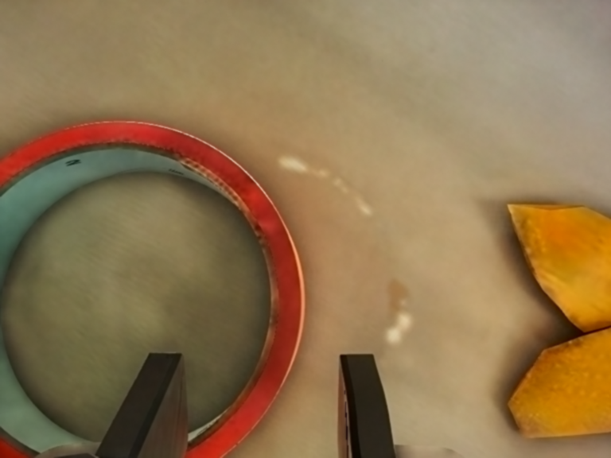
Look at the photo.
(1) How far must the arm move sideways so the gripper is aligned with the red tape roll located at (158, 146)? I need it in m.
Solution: left by 0.028 metres
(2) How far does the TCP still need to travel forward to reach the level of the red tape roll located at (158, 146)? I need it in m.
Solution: 0.048 metres
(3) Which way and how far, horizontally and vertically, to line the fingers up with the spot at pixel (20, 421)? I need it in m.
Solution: left by 0.064 metres and down by 0.025 metres
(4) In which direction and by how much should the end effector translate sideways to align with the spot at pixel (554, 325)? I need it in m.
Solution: right by 0.078 metres
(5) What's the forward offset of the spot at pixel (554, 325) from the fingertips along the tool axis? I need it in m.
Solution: 0.052 metres
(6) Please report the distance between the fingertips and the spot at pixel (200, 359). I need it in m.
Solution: 0.056 metres
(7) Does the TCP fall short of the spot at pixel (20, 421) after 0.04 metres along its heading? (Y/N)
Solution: N
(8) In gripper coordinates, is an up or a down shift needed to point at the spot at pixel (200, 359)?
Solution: down
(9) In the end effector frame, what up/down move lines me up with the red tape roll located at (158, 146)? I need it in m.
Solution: up by 0.042 metres
